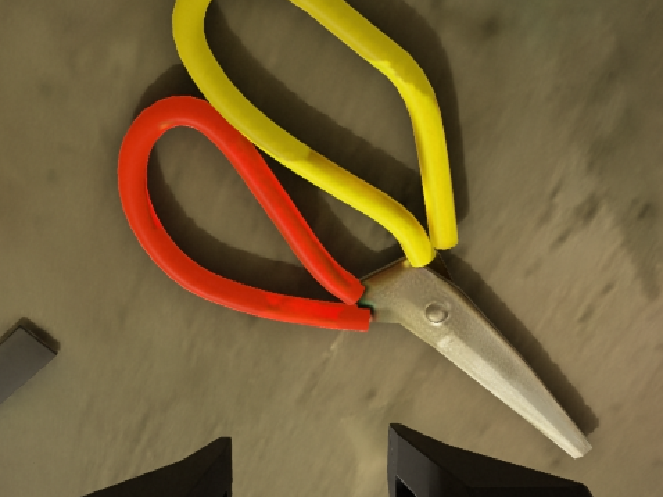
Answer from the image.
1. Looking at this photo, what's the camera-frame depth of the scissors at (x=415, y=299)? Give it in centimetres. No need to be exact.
29
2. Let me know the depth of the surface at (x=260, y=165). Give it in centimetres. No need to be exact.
26
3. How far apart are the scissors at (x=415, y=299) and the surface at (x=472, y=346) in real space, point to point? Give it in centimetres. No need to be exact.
3
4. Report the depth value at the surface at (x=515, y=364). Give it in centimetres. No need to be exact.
30
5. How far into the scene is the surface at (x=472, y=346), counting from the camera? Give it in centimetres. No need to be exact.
30
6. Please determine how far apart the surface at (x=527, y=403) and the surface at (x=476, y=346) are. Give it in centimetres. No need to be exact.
3
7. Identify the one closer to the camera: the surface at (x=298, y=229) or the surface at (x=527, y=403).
surface at (x=298, y=229)
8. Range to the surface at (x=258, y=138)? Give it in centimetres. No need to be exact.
25
